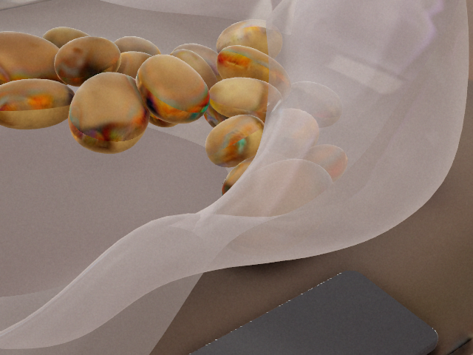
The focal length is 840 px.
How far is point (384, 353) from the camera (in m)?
0.461
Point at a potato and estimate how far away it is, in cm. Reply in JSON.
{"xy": [94, 115], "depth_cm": 57.4}
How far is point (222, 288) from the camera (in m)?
0.503
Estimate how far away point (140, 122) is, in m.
0.589
